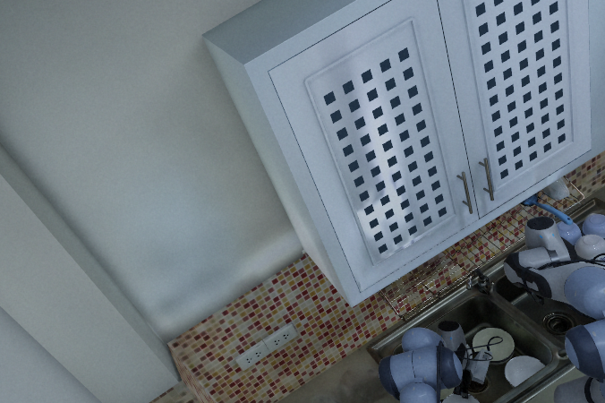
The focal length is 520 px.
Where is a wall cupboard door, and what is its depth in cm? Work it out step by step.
Pixel: (365, 149)
Opposite edges: (308, 170), (458, 108)
Apparent size = √((458 - 308)² + (170 - 108)²) = 162 px
Actual size ≈ 42.2 cm
Distance = focal length × actual size / apparent size = 520 × 42.2 / 162 = 135.5 cm
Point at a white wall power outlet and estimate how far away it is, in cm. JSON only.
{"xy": [281, 336], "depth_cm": 192.9}
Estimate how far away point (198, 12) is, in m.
1.318
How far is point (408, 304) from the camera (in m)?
2.132
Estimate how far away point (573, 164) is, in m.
1.578
